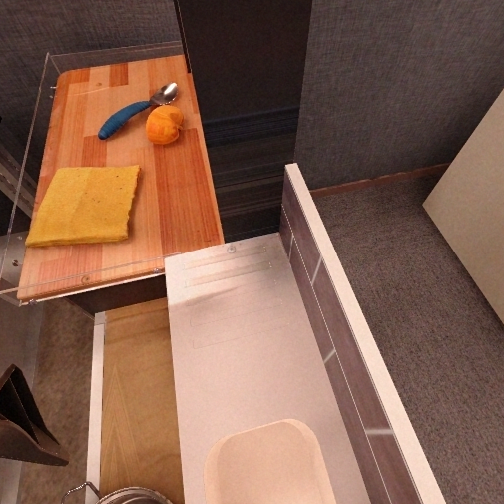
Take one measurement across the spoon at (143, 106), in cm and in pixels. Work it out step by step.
True span ~ 13.6 cm
Opposite edges: (97, 133), (177, 87)
Span in the image = sqrt((177 - 97)**2 + (133 - 87)**2) = 92 px
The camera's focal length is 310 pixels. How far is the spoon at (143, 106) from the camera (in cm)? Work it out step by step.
Distance = focal length * true span / span in the image = 310 * 13.6 / 92 = 45.8 cm
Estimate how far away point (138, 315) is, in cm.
36.8
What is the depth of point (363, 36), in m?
0.624
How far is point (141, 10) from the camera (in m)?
0.501
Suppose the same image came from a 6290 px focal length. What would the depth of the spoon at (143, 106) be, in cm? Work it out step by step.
Distance = focal length * true span / span in the image = 6290 * 13.6 / 92 = 929.8 cm
